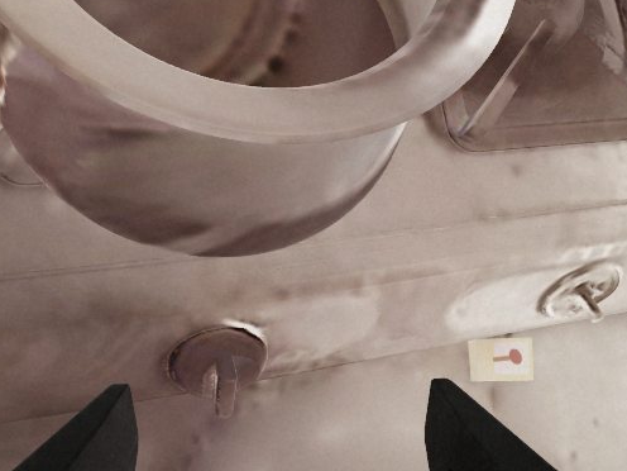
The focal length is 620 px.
Need depth of the yellow matchbox near (x=508, y=357) from the camera. I need it in cm. No need to be exact. Write numbers in words.
=> forty-six centimetres
Tell me the distance between the camera and the surface at (x=439, y=460). I need it in cm. No need to be exact. Write numbers in words.
=> ten centimetres
Distance of the surface at (x=383, y=217) from the lens, in cm? No need to be exact. Write numbers in words.
=> thirty-two centimetres
